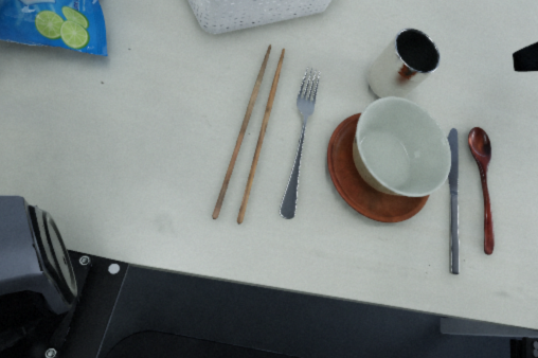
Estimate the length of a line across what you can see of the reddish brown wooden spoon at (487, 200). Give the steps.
Physical span ≈ 17.3 cm
Opposite edges: (477, 127), (494, 244)
Span in the image = √((494 − 477)² + (244 − 127)²) = 118 px
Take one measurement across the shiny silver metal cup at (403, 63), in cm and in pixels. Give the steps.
Physical span ≈ 9.7 cm
Opposite edges: (375, 93), (429, 38)
Span in the image = √((429 − 375)² + (93 − 38)²) = 77 px
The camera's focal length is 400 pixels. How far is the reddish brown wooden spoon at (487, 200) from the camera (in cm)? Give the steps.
Depth = focal length × physical span ÷ span in the image = 400 × 17.3 ÷ 118 = 58.6 cm
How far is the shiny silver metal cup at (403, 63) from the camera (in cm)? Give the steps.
Depth = focal length × physical span ÷ span in the image = 400 × 9.7 ÷ 77 = 50.4 cm
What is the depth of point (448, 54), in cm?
64.3
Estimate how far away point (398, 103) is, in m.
0.489
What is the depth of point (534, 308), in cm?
52.8
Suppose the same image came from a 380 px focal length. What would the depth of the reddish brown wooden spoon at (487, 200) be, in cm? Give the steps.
Depth = focal length × physical span ÷ span in the image = 380 × 17.3 ÷ 118 = 55.7 cm
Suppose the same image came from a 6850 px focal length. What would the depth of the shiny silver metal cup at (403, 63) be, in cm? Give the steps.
Depth = focal length × physical span ÷ span in the image = 6850 × 9.7 ÷ 77 = 862.9 cm
